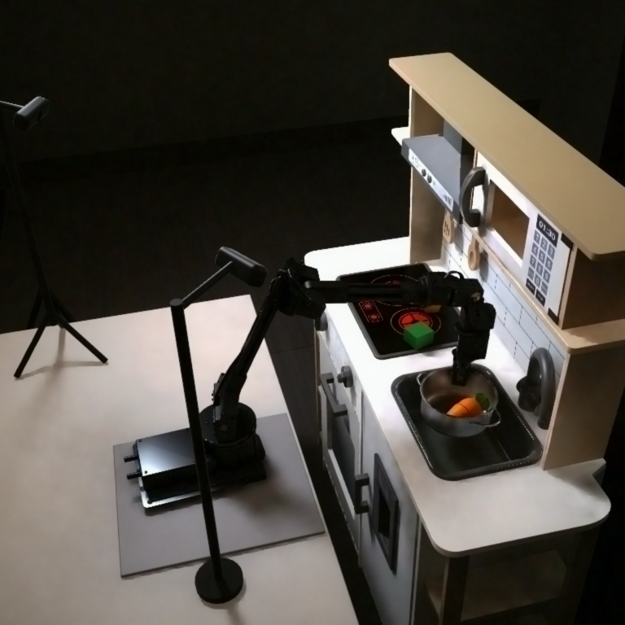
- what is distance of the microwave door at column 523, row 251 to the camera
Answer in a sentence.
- Seen from the camera, the microwave door at column 523, row 251 lies at a depth of 1.071 m.
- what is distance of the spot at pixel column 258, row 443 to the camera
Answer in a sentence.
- Seen from the camera, the spot at pixel column 258, row 443 lies at a depth of 1.354 m.
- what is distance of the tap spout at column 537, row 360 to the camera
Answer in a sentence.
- Seen from the camera, the tap spout at column 537, row 360 lies at a depth of 1.187 m.
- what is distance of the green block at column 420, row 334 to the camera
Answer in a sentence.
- Seen from the camera, the green block at column 420, row 334 lies at a depth of 1.376 m.
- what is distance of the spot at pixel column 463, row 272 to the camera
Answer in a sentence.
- Seen from the camera, the spot at pixel column 463, row 272 lies at a depth of 1.525 m.
